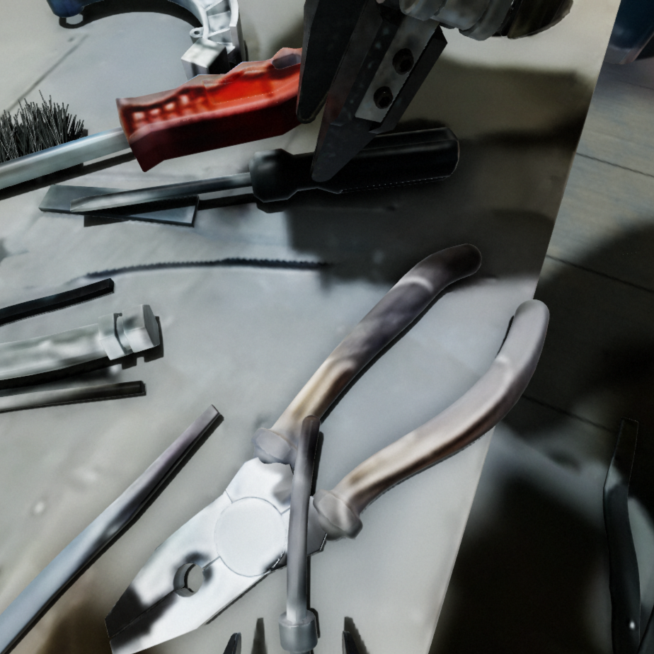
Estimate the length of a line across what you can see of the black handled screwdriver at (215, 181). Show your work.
True span ≈ 16.9 cm
Edges: (70, 200), (459, 151)
Apparent span = √((459 − 70)² + (200 − 151)²) = 392 px
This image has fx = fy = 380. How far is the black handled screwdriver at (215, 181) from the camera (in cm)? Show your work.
Depth = focal length × true span / apparent span = 380 × 16.9 / 392 = 16.4 cm
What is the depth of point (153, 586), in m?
0.11
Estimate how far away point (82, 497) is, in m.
0.13
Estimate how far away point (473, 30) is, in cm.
8.5
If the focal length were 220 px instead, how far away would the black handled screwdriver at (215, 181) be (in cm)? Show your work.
Depth = focal length × true span / apparent span = 220 × 16.9 / 392 = 9.5 cm
